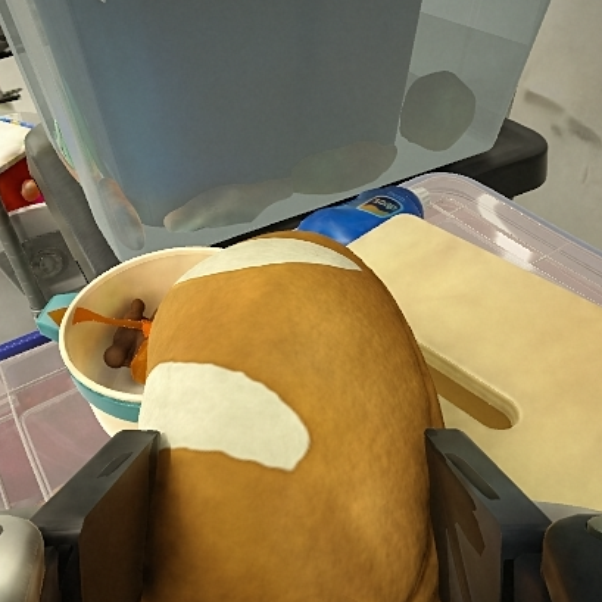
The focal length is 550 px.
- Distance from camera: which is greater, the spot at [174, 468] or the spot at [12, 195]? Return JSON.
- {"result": "spot at [12, 195]"}
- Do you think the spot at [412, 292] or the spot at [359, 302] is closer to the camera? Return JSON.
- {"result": "spot at [359, 302]"}
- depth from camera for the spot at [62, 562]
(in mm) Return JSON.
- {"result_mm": 53}
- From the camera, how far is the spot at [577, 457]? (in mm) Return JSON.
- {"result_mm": 169}
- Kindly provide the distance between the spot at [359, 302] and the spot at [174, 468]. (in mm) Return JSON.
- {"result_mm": 47}
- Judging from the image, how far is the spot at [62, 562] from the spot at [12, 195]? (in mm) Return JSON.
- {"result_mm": 932}
